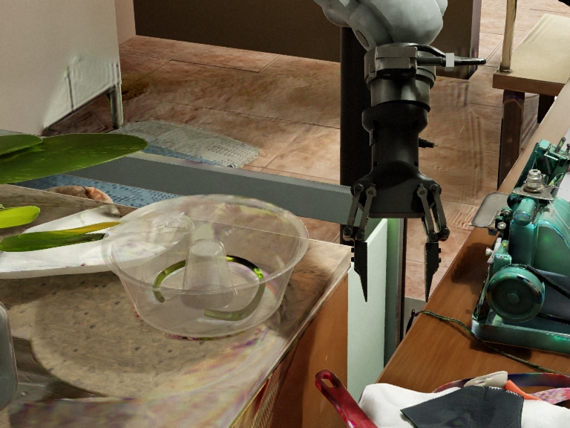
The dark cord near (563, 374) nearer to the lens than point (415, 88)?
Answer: No
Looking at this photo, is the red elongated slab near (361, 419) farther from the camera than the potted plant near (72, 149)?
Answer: No
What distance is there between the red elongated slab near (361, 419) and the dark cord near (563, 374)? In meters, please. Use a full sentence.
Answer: The real-world distance between the red elongated slab near (361, 419) and the dark cord near (563, 374) is approximately 0.35 m.
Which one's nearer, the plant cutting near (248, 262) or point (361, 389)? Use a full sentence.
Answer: Weighing the plant cutting near (248, 262) against point (361, 389) for camera distance, the nearer is the plant cutting near (248, 262).
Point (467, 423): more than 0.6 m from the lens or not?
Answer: Yes
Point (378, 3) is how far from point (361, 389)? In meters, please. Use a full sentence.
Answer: The direct distance between point (361, 389) and point (378, 3) works out to 0.58 m.
